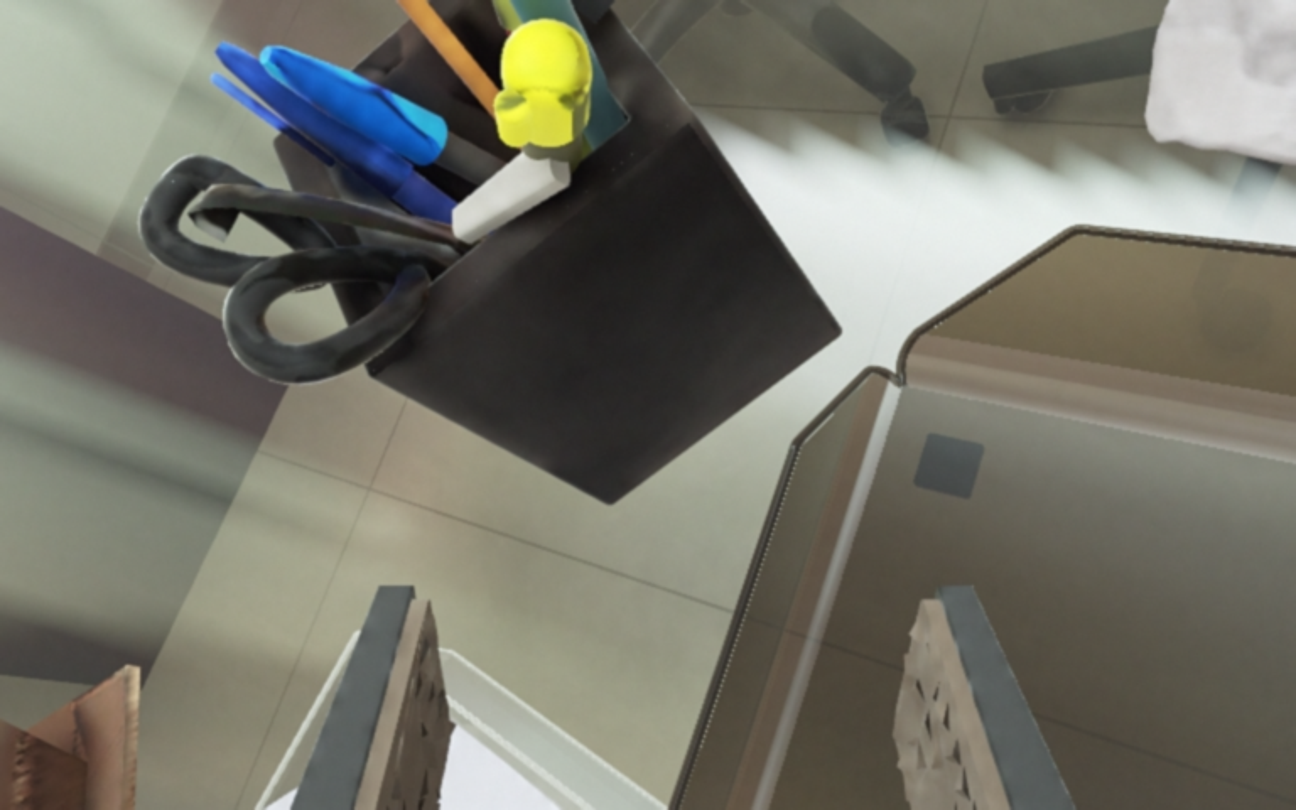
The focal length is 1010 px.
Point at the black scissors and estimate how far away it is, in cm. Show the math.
Pixel: (292, 210)
Endpoints: (141, 240), (418, 318)
Apparent size = √((418 - 141)² + (318 - 240)²) = 288 px
Physical size ≈ 5.2 cm
Depth = focal length × physical size / apparent size = 1010 × 5.2 / 288 = 18.2 cm
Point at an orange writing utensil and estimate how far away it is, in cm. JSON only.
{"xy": [475, 81], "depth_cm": 22.4}
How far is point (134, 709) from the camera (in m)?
0.33
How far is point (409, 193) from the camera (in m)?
0.23
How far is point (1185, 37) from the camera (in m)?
0.24
